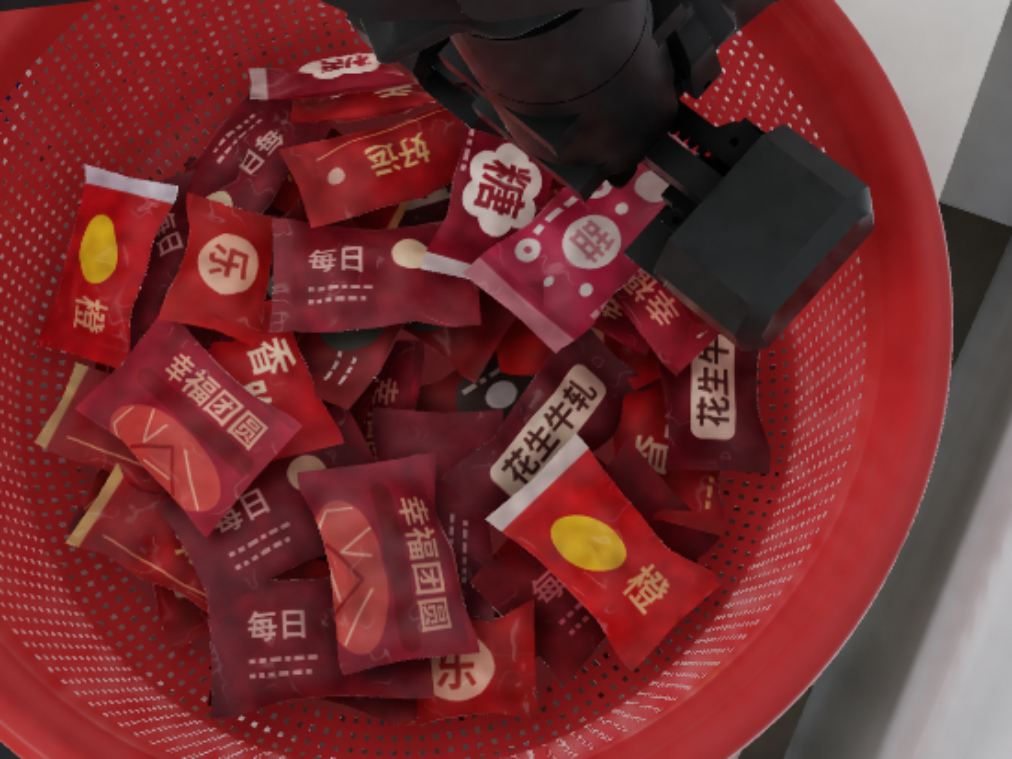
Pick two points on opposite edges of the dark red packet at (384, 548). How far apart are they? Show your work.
Actual span ≈ 7.0 cm
Opposite edges: (365, 465), (410, 659)
Span in the image = sqrt((410 - 365)^2 + (659 - 465)^2) = 199 px
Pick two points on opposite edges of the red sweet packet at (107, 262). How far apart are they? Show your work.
Actual span ≈ 6.9 cm
Opposite edges: (82, 356), (131, 178)
Span in the image = sqrt((131 - 82)^2 + (356 - 178)^2) = 185 px
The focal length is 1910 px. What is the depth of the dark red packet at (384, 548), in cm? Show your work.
Distance from the camera = focal length * actual span / span in the image = 1910 * 7.0 / 199 = 67.2 cm
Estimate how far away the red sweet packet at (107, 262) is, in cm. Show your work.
Distance from the camera = focal length * actual span / span in the image = 1910 * 6.9 / 185 = 71.2 cm
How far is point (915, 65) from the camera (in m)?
0.75
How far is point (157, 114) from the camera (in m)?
0.75
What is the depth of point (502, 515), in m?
0.66
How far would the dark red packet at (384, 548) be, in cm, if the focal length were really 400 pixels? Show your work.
Distance from the camera = focal length * actual span / span in the image = 400 * 7.0 / 199 = 14.1 cm
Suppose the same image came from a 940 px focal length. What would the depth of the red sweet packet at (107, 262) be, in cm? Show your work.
Distance from the camera = focal length * actual span / span in the image = 940 * 6.9 / 185 = 35.1 cm
